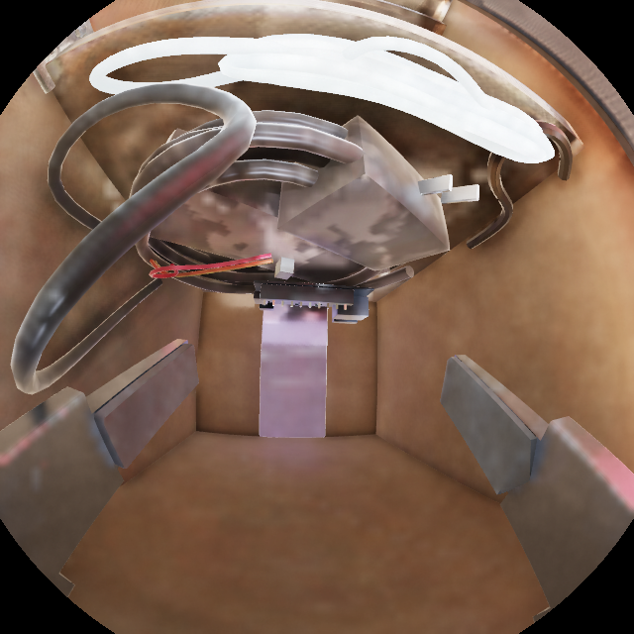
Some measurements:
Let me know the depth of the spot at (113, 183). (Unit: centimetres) I'd say 9.1 centimetres.
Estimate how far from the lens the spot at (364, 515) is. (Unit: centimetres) The camera is 10.5 centimetres from the spot at (364, 515).
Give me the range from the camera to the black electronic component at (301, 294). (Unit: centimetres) Looks like 14.0 centimetres.
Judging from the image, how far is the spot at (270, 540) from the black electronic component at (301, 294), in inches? Around 4.9 inches.
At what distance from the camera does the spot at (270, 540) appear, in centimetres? The depth is 8.2 centimetres.
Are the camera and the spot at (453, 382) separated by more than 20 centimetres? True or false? False
